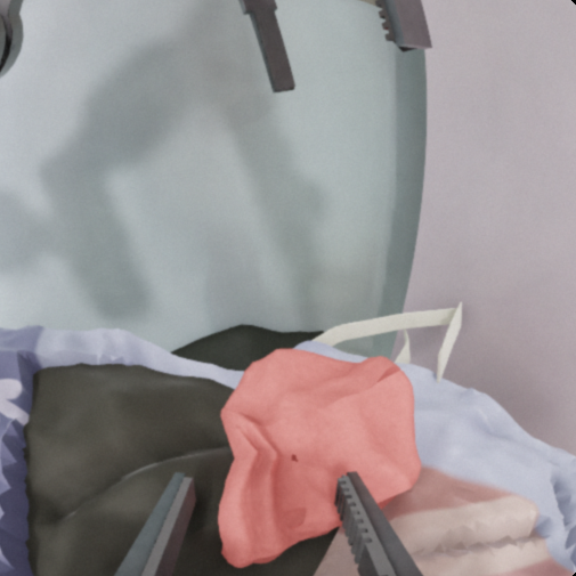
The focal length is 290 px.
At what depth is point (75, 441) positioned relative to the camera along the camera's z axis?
9.4cm

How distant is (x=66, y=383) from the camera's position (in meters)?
0.13

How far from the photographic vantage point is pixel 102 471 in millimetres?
93

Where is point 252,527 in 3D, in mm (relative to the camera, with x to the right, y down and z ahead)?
(-10, 84, 77)

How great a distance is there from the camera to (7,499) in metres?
0.05

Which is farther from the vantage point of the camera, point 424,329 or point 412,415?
point 424,329

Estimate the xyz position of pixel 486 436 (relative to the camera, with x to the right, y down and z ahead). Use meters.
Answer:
(0.118, 0.085, 0.128)

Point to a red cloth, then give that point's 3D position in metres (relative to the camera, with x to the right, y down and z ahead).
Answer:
(284, 398), at (-0.001, 0.049, 0.122)

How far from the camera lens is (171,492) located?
0.226 ft

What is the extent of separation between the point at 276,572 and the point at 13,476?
0.385ft

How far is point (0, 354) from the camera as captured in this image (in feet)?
0.35

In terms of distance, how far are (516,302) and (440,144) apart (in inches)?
6.52

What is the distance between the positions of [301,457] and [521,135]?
0.27 meters

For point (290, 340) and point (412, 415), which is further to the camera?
point (290, 340)

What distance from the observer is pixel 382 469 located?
99mm

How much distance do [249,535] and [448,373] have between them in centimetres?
29.1

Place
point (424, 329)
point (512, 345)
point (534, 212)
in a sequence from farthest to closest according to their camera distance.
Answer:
point (424, 329)
point (512, 345)
point (534, 212)

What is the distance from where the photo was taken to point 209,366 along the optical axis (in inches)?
8.34
